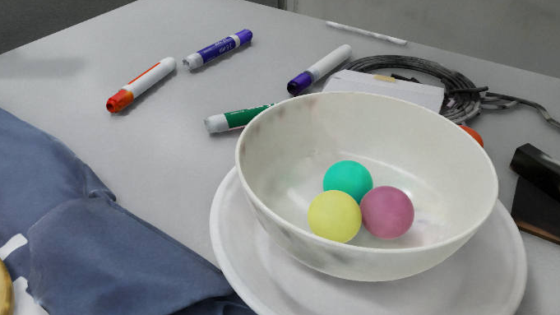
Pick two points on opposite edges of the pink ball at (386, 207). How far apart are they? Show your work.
True size ~ 3.8 cm
Opposite edges: (386, 185), (386, 239)
Size in pixels = 239 - 185 = 54 px
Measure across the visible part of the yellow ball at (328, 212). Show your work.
True size ~ 3.8 cm
Opposite edges: (309, 206), (360, 224)
Size in pixels = sqrt((360 - 309)**2 + (224 - 206)**2) = 54 px
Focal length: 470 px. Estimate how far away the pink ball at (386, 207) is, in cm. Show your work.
Depth = focal length * true size / size in pixels = 470 * 3.8 / 54 = 33.1 cm
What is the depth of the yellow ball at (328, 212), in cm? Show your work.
Depth = focal length * true size / size in pixels = 470 * 3.8 / 54 = 33.1 cm
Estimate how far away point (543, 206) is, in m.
0.39
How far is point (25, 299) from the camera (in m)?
0.33
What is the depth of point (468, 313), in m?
0.30
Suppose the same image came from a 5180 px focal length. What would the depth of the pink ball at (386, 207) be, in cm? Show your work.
Depth = focal length * true size / size in pixels = 5180 * 3.8 / 54 = 364.5 cm
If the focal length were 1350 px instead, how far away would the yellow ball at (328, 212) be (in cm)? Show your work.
Depth = focal length * true size / size in pixels = 1350 * 3.8 / 54 = 95.0 cm
